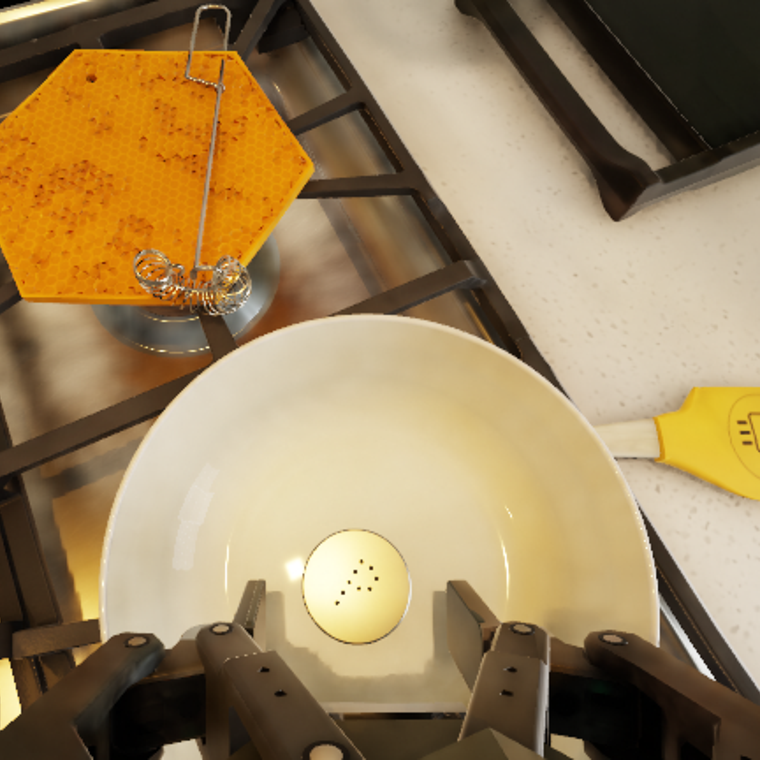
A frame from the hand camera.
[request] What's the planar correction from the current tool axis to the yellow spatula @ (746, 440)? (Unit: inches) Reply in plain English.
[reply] To center the yellow spatula @ (746, 440) on the tool axis, the gripper moves 8.4 in to the right and 1.7 in up.
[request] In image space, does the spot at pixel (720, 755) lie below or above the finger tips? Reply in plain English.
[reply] The spot at pixel (720, 755) appears below the finger tips in the picture.
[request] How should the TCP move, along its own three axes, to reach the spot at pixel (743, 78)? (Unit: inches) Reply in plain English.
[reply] The TCP reaches the spot at pixel (743, 78) after a tool-frame translation of 10.7 in to the right, 10.8 in up and 7.4 in forward.
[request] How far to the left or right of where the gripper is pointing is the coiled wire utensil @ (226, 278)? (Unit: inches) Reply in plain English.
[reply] The left-right offset of the coiled wire utensil @ (226, 278) with respect to the end effector is 2.1 in to the left.
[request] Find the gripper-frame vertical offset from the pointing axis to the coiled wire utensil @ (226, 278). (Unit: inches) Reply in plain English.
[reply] The gripper's vertical error to the coiled wire utensil @ (226, 278), expressed in its own frame, is 4.7 in up.
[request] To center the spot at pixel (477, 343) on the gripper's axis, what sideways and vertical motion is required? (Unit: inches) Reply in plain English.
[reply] The sideways and vertical offset from the gripper's axis to the spot at pixel (477, 343) is 1.8 in to the right and 3.4 in up.
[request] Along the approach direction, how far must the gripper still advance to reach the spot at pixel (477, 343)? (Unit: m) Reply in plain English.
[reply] Along the tool axis, the spot at pixel (477, 343) sits beyond the tool tip by 0.025 m.
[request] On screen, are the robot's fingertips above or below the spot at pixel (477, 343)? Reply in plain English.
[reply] The robot's fingertips appear below the spot at pixel (477, 343) in the shot.
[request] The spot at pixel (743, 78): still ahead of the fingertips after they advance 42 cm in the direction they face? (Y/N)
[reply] N
